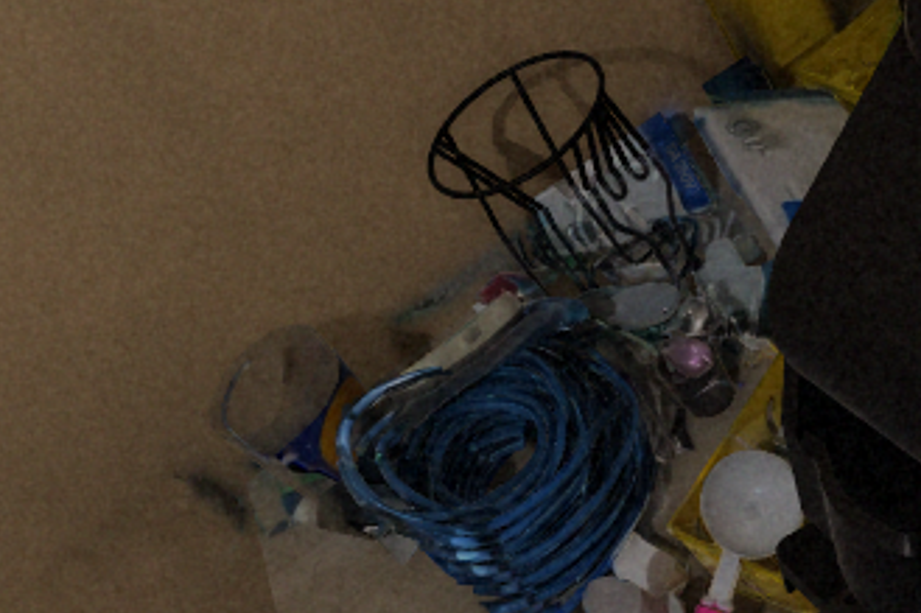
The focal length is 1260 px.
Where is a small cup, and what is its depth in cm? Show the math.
Pixel: (692, 365)
Edge pixels: (665, 341), (728, 405)
Apparent size = √((728 − 665)² + (405 − 341)²) = 90 px
Real size ≈ 4.4 cm
Depth = focal length × real size ÷ apparent size = 1260 × 4.4 ÷ 90 = 61.6 cm
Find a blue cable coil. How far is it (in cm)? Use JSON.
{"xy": [575, 516], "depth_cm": 56.7}
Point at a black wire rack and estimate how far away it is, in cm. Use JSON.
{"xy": [606, 116], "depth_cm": 61.1}
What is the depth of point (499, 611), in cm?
59.0
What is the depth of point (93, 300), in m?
0.690
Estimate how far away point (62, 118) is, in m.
0.636
